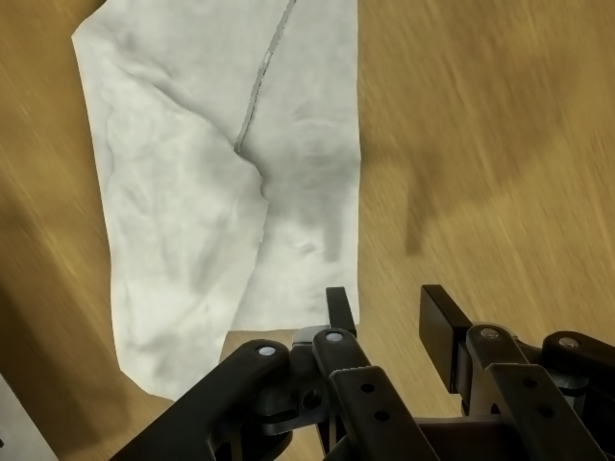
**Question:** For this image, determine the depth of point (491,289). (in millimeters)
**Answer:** 207

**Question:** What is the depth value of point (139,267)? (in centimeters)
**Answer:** 17.1

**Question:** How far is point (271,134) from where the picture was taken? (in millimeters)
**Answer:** 182

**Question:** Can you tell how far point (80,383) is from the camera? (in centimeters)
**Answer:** 21.1

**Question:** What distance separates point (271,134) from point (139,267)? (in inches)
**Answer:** 2.8

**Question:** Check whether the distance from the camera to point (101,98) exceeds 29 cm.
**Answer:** no

